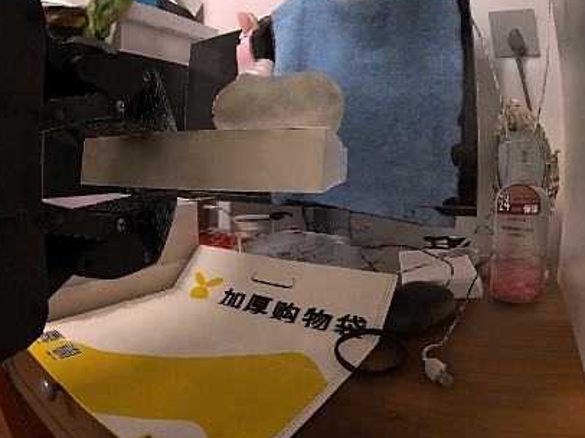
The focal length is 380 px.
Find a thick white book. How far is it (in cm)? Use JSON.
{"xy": [153, 163], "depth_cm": 15.9}
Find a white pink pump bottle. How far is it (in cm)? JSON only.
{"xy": [519, 209], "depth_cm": 36.7}
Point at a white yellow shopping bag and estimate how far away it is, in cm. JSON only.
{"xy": [234, 330], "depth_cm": 33.6}
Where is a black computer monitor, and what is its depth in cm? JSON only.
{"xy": [471, 153], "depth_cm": 49.5}
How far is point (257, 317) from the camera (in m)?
0.370
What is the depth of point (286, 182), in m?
0.149
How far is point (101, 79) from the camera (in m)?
0.114
